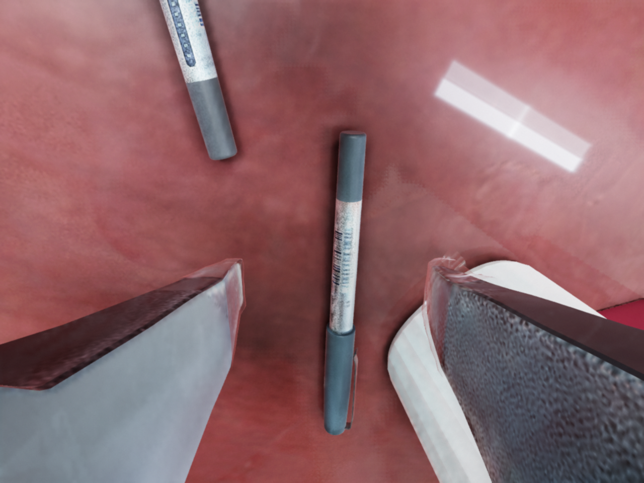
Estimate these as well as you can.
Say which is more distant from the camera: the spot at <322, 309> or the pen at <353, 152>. spot at <322, 309>
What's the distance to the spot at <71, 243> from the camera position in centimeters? 12.8
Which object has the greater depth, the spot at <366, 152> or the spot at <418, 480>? spot at <418, 480>
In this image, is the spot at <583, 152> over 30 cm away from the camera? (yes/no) No
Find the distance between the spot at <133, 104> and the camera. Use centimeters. 11.4
